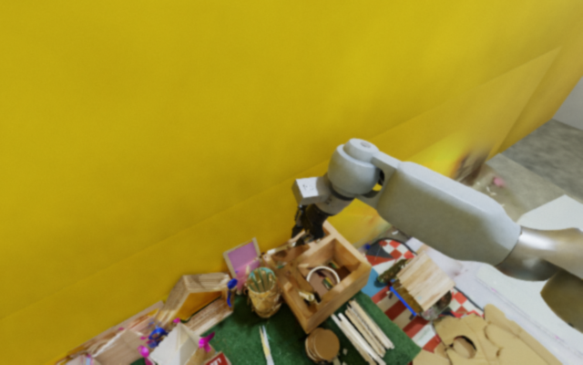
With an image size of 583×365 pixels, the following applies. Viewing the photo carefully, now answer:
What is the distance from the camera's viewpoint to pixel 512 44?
33.43 inches

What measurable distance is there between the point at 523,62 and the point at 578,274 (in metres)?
0.986

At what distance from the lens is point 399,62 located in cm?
59.6

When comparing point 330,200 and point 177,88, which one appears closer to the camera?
point 177,88

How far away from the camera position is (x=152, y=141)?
39.2 centimetres

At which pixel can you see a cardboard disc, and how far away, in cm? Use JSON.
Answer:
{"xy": [326, 338], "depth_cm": 62.6}

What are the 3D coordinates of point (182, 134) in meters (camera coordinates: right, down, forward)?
(-0.165, -0.072, 0.411)

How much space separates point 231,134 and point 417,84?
0.504m

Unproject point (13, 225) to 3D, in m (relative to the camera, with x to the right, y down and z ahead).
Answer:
(-0.362, 0.056, 0.353)

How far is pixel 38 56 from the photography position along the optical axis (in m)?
0.275

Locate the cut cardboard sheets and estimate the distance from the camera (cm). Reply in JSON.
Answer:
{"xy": [488, 357], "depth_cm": 83.2}

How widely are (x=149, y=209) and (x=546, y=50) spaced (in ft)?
4.766

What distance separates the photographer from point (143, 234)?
47.8 centimetres

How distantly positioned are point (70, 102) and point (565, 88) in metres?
2.227

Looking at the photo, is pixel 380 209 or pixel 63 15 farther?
pixel 380 209

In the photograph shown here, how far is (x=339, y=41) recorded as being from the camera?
47.3 cm

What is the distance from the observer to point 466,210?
0.375 metres

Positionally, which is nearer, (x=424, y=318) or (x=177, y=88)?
(x=177, y=88)

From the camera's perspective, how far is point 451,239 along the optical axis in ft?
1.302
